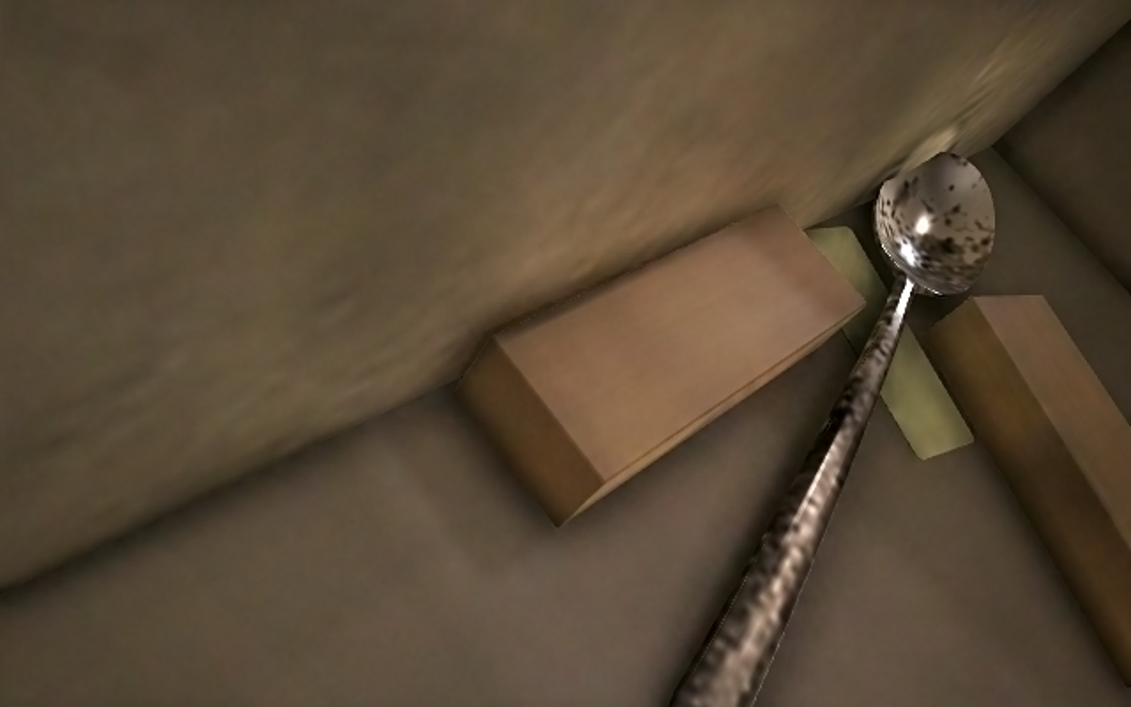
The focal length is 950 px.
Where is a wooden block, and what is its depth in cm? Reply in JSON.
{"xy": [580, 419], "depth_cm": 12.7}
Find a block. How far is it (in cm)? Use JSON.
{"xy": [1024, 380], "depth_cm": 18.2}
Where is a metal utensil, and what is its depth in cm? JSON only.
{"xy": [951, 248], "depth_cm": 22.1}
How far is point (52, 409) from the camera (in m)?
0.079
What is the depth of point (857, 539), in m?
0.159
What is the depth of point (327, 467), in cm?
12.4
